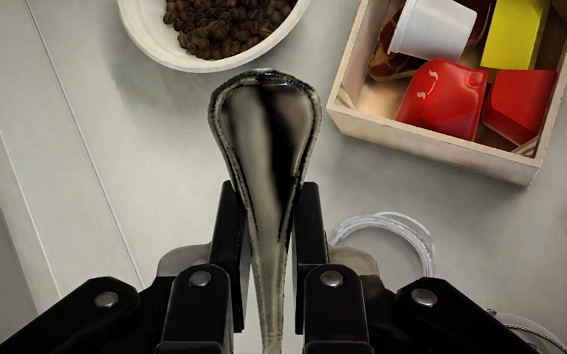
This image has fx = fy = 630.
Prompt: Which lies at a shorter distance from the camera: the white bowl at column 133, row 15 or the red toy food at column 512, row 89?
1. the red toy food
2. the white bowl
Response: 1

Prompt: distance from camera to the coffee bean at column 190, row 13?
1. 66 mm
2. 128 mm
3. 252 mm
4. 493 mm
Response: 4

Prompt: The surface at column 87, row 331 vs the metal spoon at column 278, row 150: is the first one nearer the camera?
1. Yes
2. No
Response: 1

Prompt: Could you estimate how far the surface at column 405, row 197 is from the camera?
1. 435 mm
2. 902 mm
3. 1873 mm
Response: 1

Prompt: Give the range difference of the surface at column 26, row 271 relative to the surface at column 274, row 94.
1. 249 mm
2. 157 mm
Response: 1

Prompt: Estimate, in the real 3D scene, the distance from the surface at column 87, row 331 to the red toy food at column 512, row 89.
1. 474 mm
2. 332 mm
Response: 2

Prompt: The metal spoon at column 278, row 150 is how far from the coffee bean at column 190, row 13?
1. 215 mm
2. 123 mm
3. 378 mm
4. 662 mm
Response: 3

